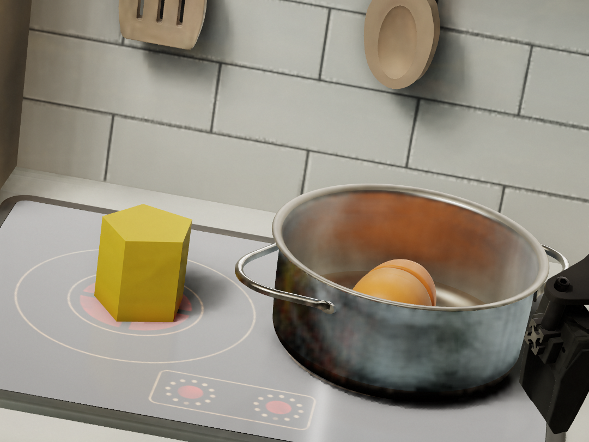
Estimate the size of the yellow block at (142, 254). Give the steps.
Actual size ≈ 5.3 cm
Edges: (135, 322), (148, 205)
Apparent size = √((148 - 135)² + (322 - 205)²) = 118 px
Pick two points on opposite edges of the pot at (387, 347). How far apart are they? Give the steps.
Actual size ≈ 12.2 cm
Edges: (273, 218), (519, 355)
Apparent size = √((519 - 273)² + (355 - 218)²) = 282 px
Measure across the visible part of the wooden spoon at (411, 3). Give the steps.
Actual size ≈ 3.2 cm
Edges: (370, 3), (436, 3)
Apparent size = 436 - 370 = 66 px
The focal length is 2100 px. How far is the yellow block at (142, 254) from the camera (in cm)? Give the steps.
Depth = focal length · actual size / apparent size = 2100 · 5.3 / 118 = 94.3 cm
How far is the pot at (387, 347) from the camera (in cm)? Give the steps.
Depth = focal length · actual size / apparent size = 2100 · 12.2 / 282 = 90.9 cm
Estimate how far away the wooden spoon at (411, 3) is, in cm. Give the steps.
Depth = focal length · actual size / apparent size = 2100 · 3.2 / 66 = 101.8 cm
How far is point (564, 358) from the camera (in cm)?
75.0
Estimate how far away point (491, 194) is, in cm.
103.9
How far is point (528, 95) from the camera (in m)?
1.02
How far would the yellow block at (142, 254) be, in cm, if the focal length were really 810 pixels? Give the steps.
Depth = focal length · actual size / apparent size = 810 · 5.3 / 118 = 36.4 cm
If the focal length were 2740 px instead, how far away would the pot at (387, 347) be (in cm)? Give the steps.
Depth = focal length · actual size / apparent size = 2740 · 12.2 / 282 = 118.5 cm
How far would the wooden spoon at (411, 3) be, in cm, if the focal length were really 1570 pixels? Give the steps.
Depth = focal length · actual size / apparent size = 1570 · 3.2 / 66 = 76.1 cm
